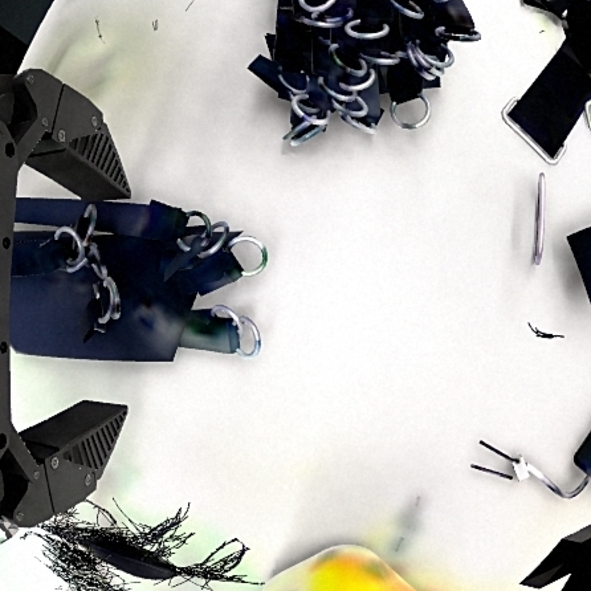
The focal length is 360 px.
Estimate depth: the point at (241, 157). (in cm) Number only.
19.4
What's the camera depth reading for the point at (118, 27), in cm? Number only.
21.7
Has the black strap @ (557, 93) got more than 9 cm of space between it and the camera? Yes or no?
Yes.
